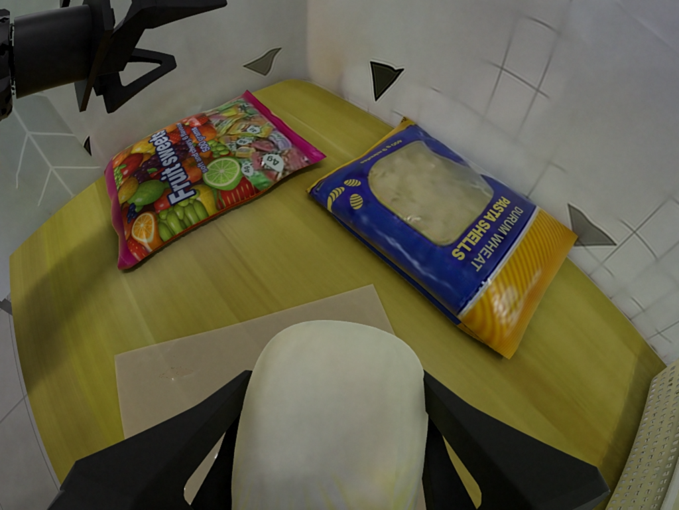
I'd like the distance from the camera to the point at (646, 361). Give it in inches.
9.0 in.
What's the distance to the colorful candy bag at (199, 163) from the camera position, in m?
0.310 m.
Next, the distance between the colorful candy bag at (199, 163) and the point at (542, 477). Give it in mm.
365 mm.
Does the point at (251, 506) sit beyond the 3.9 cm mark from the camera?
Yes.
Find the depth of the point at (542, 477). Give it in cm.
3.7 cm.
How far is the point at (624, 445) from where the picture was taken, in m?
0.181 m.
